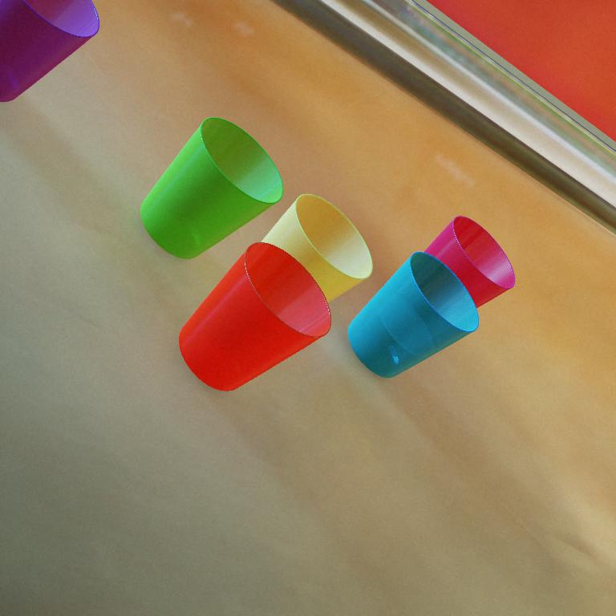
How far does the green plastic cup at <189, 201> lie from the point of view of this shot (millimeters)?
1021
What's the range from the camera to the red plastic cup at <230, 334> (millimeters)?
956
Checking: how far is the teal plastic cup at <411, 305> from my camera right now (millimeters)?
1121
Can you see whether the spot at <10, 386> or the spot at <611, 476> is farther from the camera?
spot at <611, 476>
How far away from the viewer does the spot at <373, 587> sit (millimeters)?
989
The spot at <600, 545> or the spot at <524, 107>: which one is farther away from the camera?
spot at <524, 107>
